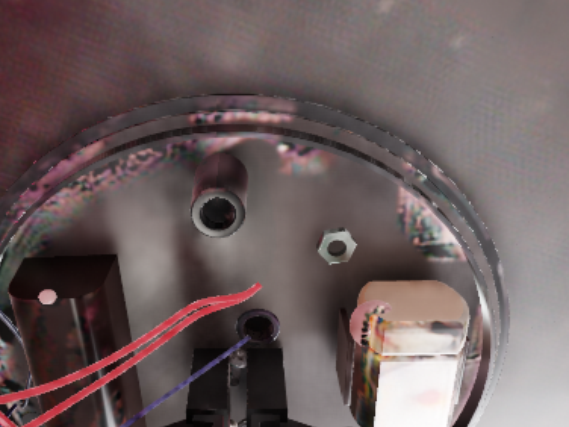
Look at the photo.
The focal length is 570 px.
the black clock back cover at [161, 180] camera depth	4 inches
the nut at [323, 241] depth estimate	4 inches
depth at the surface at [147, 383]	5 inches
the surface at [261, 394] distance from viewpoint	4 inches
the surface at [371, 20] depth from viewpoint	4 inches
